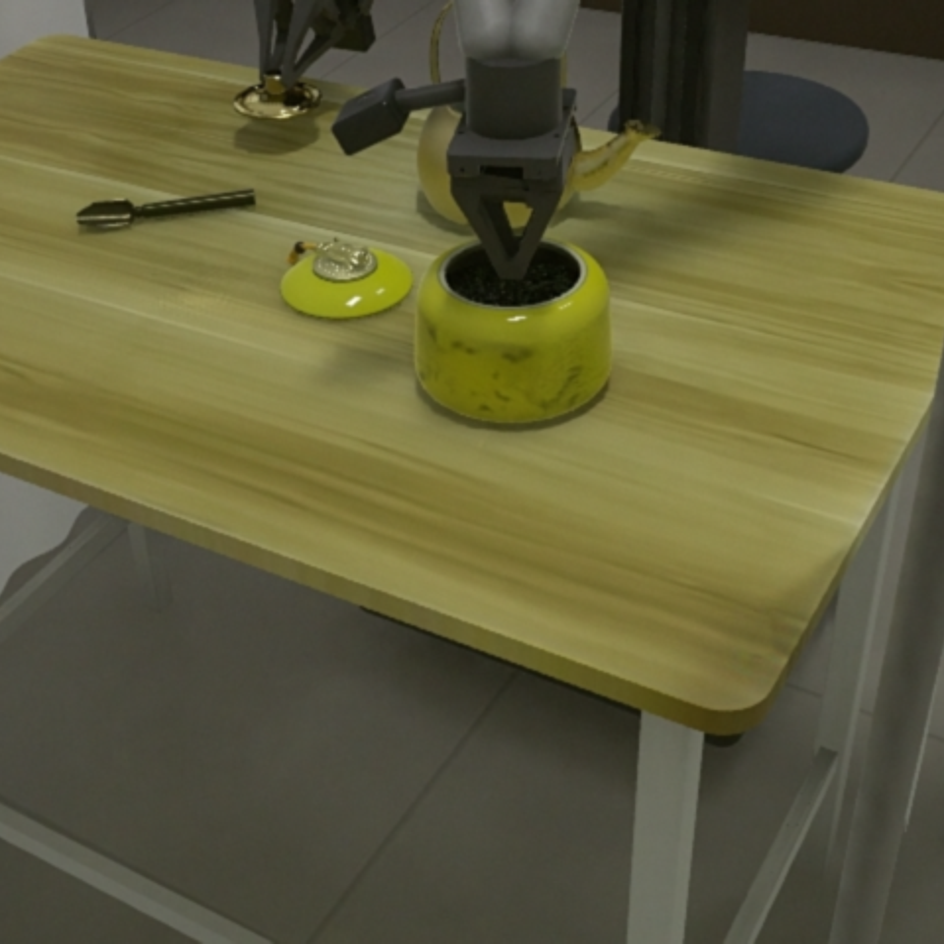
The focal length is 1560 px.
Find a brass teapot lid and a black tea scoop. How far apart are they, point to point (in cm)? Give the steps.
Brass teapot lid: pixel (256, 101), depth ≈ 135.6 cm
Black tea scoop: pixel (118, 213), depth ≈ 128.5 cm
Gap in the image plane ≈ 15.7 cm
Depth gap = 135.6 - 128.5 = 7.1 cm
Straight-line distance = sqrt(gap in the image plane^2 + depth gap^2) = sqrt(15.7^2 + 7.1^2) = 17.2 cm
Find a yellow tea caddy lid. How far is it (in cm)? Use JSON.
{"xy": [337, 270], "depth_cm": 114.7}
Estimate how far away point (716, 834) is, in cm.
164.9
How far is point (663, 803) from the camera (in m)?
0.94
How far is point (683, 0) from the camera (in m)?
1.54
